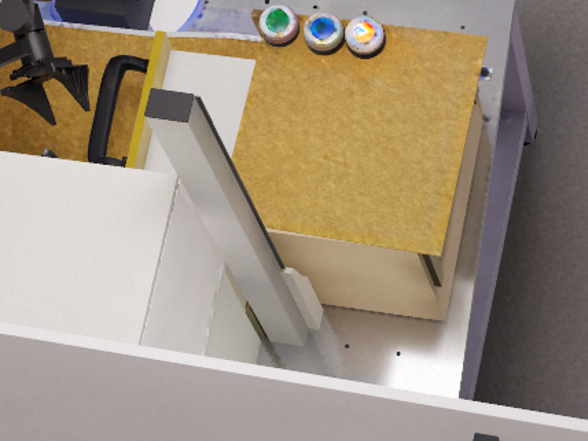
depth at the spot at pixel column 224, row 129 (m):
4.77
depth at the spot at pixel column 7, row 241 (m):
4.20
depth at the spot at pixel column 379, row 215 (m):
4.54
